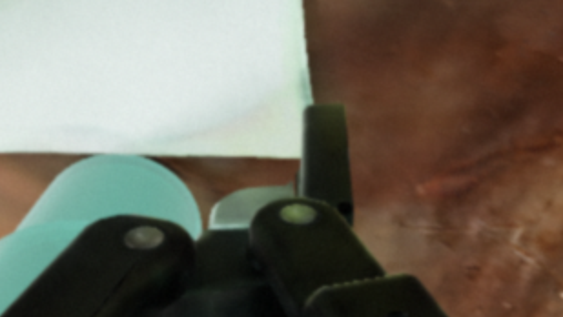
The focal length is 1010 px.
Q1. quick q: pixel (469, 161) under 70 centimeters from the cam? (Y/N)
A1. Y.

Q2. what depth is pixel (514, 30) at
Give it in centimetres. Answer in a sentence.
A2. Pixel (514, 30) appears at a camera distance of 37.7 centimeters.

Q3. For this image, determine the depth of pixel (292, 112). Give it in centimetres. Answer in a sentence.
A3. From where the picture was taken, pixel (292, 112) is about 38.6 centimeters away.

